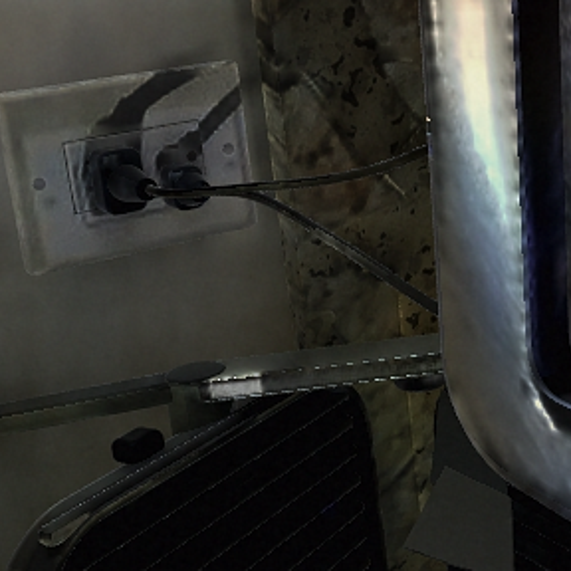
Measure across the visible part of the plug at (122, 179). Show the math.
Actual size: about 3.1 cm
Endpoints: (117, 144), (128, 211)
Size in pixels = sqrt((128 - 117)^2 + (211 - 144)^2) = 68 px
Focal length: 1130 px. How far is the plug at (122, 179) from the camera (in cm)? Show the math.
Distance from the camera = focal length * actual size / size in pixels = 1130 * 3.1 / 68 = 51.5 cm
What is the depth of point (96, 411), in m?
0.50
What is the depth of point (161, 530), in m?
0.46
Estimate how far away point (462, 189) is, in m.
0.27
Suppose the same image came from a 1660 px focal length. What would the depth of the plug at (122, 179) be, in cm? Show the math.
Distance from the camera = focal length * actual size / size in pixels = 1660 * 3.1 / 68 = 75.7 cm
